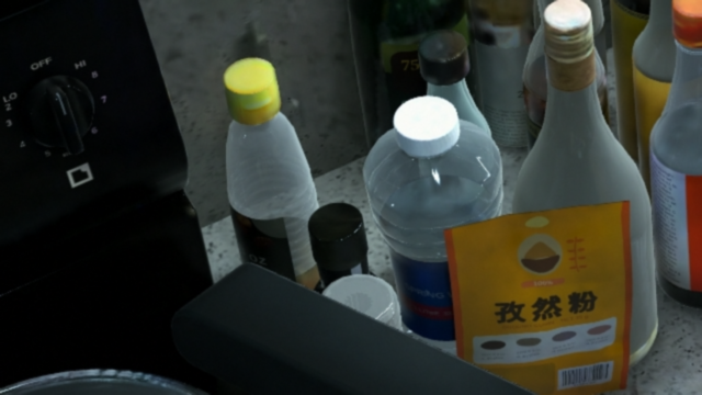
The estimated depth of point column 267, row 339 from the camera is 3ft.
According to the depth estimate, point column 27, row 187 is 5ft from the camera.
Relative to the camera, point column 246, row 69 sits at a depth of 5ft.
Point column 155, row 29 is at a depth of 5ft.
